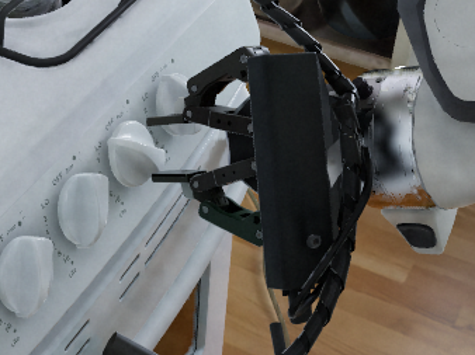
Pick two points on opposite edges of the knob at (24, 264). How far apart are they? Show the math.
True span ≈ 5.3 cm
Endpoints: (24, 235), (24, 316)
Span in pixels = 316 - 235 = 81 px
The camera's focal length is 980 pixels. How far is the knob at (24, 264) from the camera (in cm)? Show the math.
Distance = focal length · true span / span in pixels = 980 · 5.3 / 81 = 64.1 cm
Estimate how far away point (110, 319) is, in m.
0.80
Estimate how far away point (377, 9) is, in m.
2.29
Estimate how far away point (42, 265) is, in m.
0.64
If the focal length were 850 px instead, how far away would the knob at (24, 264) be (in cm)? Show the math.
Distance = focal length · true span / span in pixels = 850 · 5.3 / 81 = 55.6 cm
